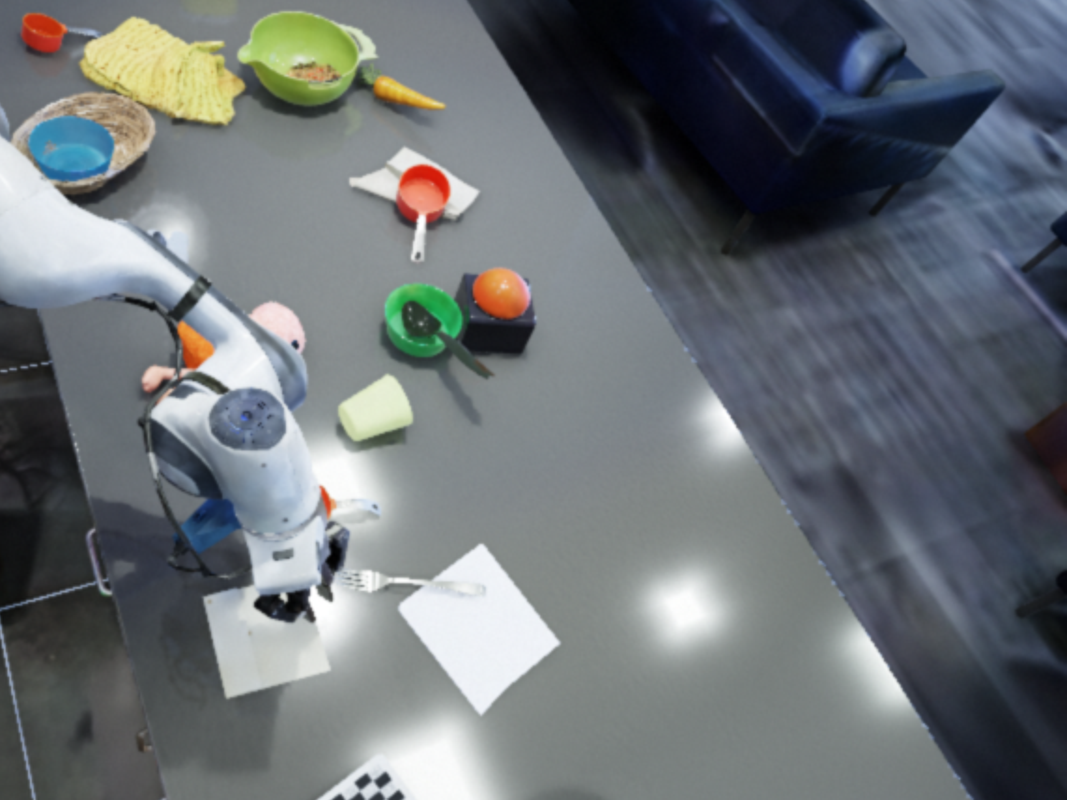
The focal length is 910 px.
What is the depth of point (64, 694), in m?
1.857
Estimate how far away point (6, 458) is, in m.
2.093
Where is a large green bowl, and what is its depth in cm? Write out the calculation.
Position in the image: (305, 45)
Edges: (267, 15), (346, 89)
Apparent span = sqrt((346 - 267)**2 + (89 - 15)**2) = 108 px
Physical span ~ 19.6 cm
Distance from the camera = focal length * physical span / apparent span = 910 * 19.6 / 108 = 165.1 cm
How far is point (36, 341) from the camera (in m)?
2.274
